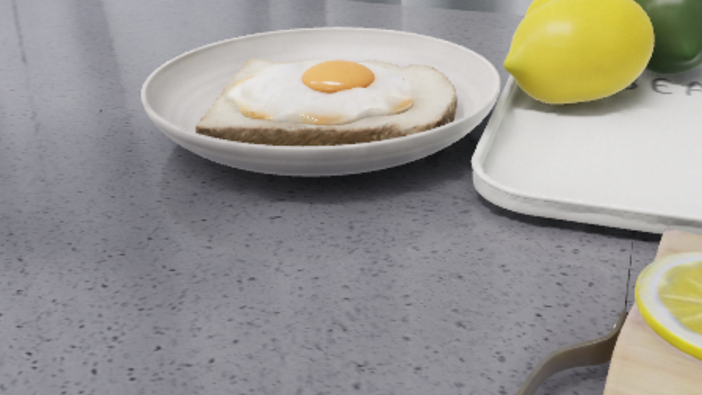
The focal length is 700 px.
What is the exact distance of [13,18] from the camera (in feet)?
2.097

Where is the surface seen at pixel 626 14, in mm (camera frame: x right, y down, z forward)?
(149, -98, 381)

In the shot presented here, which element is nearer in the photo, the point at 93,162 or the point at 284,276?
the point at 284,276

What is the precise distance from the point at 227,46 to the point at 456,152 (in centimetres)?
17.6

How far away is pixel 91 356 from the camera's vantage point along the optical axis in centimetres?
23.4

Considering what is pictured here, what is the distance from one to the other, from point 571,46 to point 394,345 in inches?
8.52

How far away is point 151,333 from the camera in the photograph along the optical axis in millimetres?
244

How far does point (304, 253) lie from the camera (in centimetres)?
28.7

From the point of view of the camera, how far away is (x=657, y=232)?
28.4cm

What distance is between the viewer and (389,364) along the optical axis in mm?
227

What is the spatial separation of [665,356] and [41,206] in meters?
0.272

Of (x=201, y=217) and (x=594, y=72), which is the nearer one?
(x=201, y=217)

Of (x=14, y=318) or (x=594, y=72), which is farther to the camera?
(x=594, y=72)

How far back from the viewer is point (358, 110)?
0.358 metres

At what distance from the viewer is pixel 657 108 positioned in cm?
40.4

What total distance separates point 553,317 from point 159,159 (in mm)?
222

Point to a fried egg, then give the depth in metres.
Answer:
(276, 93), 0.372 metres

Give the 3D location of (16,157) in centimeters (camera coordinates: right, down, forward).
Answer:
(-17.8, -2.1, 37.6)
